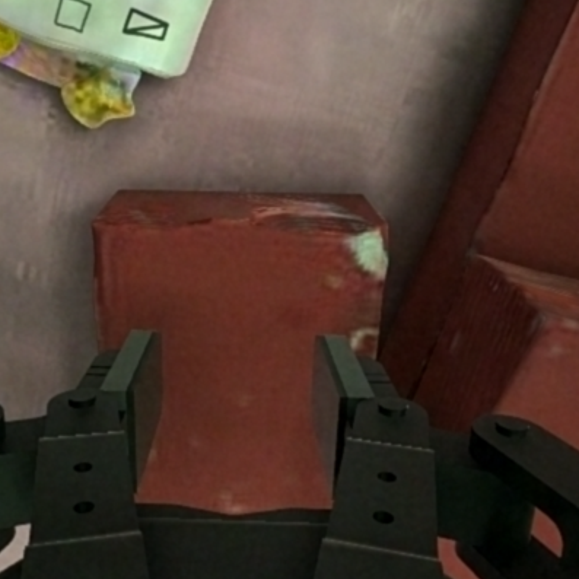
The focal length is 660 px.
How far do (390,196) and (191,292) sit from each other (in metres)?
0.104

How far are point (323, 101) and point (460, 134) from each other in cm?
6.1

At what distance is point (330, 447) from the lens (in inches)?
5.20

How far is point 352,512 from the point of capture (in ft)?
0.257

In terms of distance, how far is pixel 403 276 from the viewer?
0.323m

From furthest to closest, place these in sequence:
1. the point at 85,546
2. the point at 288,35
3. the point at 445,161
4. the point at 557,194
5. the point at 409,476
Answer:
the point at 445,161 → the point at 288,35 → the point at 557,194 → the point at 409,476 → the point at 85,546

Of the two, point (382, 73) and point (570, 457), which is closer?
point (570, 457)

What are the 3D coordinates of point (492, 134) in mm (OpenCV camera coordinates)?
(78, -60, 270)

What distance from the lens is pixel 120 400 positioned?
121mm

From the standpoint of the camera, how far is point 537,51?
0.247 meters

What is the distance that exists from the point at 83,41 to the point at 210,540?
208mm

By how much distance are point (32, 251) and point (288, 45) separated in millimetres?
149

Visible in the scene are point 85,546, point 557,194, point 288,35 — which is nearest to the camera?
point 85,546

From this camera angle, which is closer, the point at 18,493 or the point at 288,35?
the point at 18,493

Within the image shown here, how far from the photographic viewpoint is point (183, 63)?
9.90 inches

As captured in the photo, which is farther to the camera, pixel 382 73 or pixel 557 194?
pixel 382 73

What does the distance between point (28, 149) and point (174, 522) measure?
0.246 m

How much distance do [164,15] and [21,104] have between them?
3.38 inches

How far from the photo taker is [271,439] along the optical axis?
0.292m

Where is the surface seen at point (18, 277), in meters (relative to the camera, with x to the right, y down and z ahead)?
(-0.132, -0.006, 0.311)

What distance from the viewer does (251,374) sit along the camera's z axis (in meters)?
0.278

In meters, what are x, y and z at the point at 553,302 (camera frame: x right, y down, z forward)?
(0.083, 0.004, 0.219)

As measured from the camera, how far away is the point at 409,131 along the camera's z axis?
0.970ft
